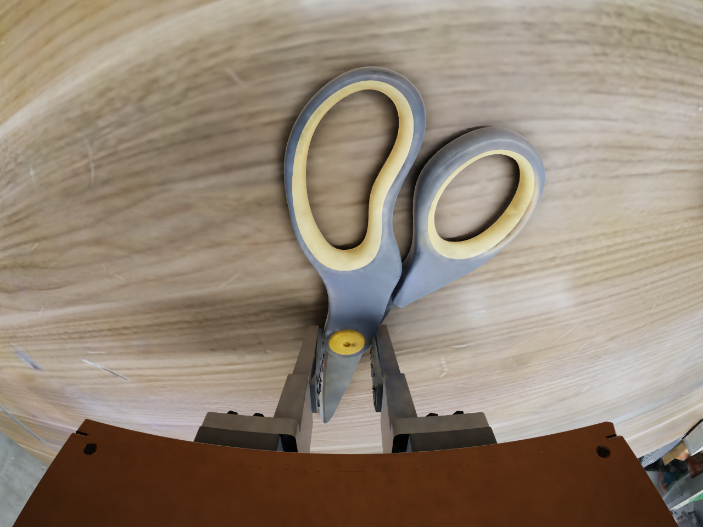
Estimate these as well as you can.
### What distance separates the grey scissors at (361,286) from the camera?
approximately 131 millimeters

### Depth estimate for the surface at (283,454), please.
approximately 75 millimeters

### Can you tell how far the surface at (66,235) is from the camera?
approximately 129 millimeters

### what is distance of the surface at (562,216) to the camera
approximately 125 millimeters

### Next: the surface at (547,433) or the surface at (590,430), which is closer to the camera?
the surface at (590,430)

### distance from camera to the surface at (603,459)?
approximately 64 millimeters

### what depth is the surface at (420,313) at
approximately 158 millimeters

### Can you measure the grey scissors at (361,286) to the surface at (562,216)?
approximately 87 millimeters

